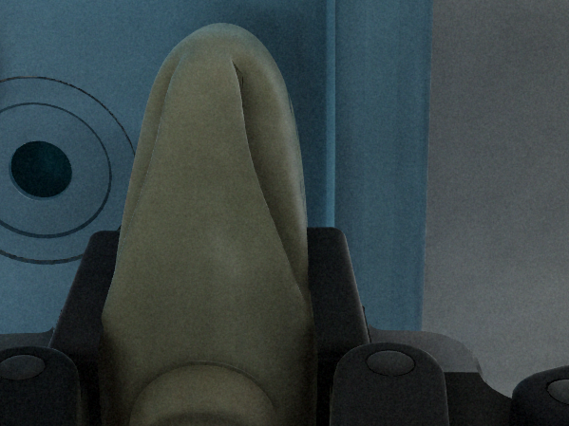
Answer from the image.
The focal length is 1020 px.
the spot at (15, 93) distance to camera: 286 mm.
the spot at (6, 106) camera distance: 287 mm.
estimated depth of the spot at (11, 368): 107 mm.
estimated depth of the spot at (292, 25): 275 mm.
which nearer the spot at (288, 140) or the spot at (412, 179): The spot at (288, 140).
